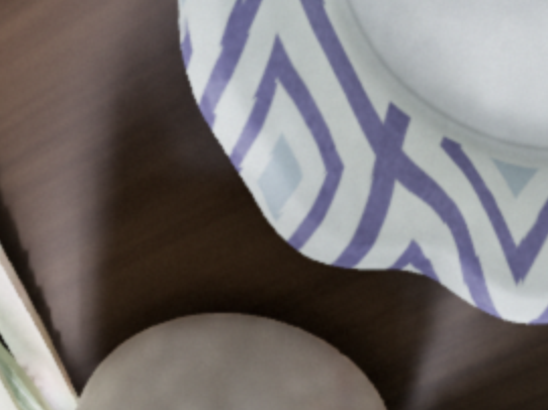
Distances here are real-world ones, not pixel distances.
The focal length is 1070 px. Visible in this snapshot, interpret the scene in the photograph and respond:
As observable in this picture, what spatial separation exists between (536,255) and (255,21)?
0.237 feet

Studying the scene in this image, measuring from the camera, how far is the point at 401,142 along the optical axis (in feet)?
0.700

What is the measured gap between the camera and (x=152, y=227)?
0.800 feet

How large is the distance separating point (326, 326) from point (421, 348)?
0.077 ft

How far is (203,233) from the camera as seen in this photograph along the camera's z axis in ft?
0.798

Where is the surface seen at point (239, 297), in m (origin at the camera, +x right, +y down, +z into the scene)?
(-0.008, 0.022, 0.251)

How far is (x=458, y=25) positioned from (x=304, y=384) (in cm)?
8.2

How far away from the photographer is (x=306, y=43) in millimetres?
200

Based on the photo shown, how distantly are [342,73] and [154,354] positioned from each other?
75 mm

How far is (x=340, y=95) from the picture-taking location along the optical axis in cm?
20.6

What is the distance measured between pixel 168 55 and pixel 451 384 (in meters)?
0.105

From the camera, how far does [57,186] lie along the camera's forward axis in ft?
0.791

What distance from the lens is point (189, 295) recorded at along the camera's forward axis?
0.252 metres

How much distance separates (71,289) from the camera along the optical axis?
255 mm

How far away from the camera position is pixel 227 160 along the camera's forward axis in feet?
0.764

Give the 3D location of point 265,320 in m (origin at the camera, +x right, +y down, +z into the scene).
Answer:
(-0.002, 0.026, 0.244)

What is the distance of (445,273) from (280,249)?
0.162ft

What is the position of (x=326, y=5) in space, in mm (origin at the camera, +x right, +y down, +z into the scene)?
(10, -38, 206)
